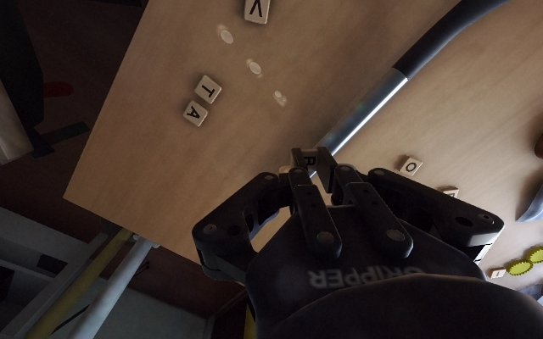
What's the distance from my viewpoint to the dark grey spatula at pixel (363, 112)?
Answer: 179 mm
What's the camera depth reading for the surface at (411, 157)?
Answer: 227 mm
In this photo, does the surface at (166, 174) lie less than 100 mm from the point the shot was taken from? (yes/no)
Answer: no
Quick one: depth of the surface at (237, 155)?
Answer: 226 mm
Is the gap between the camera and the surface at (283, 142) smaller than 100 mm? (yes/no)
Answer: no
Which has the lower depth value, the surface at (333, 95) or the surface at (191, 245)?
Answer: the surface at (333, 95)
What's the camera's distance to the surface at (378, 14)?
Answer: 167 mm
